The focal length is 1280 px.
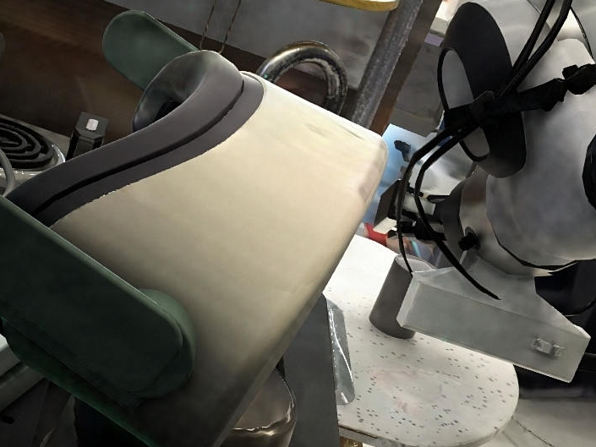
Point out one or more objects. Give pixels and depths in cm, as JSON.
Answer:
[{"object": "faucet", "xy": [275, 66], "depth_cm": 106.9}]

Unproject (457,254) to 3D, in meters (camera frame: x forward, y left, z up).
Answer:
(0.931, -0.116, -0.023)

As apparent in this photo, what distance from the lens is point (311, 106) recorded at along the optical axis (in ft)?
1.577

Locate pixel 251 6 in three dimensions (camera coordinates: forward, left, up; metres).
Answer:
(1.165, 0.042, 0.198)

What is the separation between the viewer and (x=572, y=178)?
727 millimetres

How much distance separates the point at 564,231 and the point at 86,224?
44.0 centimetres

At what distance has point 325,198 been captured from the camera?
411 millimetres

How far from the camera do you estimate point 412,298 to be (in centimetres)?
86.9

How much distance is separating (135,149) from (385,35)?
0.796m

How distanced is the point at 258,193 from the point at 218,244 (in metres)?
0.026

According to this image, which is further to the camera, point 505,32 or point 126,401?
point 505,32

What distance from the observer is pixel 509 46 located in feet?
2.475

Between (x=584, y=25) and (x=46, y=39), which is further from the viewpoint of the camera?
(x=46, y=39)

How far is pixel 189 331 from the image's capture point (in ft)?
1.220

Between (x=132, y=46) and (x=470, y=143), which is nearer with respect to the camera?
(x=132, y=46)

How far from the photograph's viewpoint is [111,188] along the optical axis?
383 mm

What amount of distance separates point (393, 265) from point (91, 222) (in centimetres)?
72.1

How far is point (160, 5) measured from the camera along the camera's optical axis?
1.162 m
